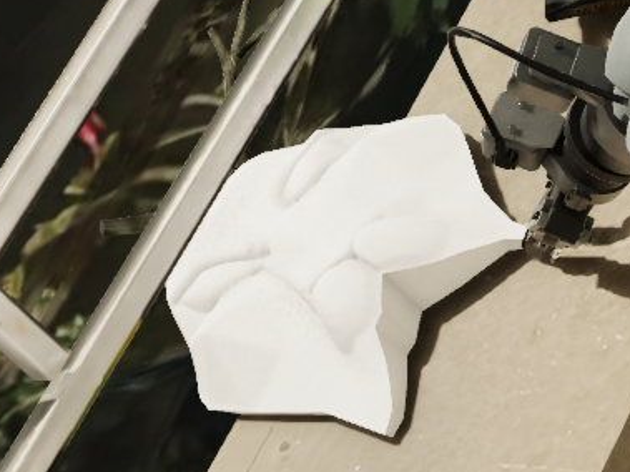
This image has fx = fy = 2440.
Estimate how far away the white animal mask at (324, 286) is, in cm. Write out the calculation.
Physical size ≈ 28.1 cm
Endpoints: (237, 413), (443, 114)
Apparent size = √((443 − 237)² + (413 − 114)²) = 363 px
Distance from the camera = focal length × physical size / apparent size = 2440 × 28.1 / 363 = 188.9 cm
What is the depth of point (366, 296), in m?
1.75
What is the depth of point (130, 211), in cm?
329.7
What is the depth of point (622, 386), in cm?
162.8
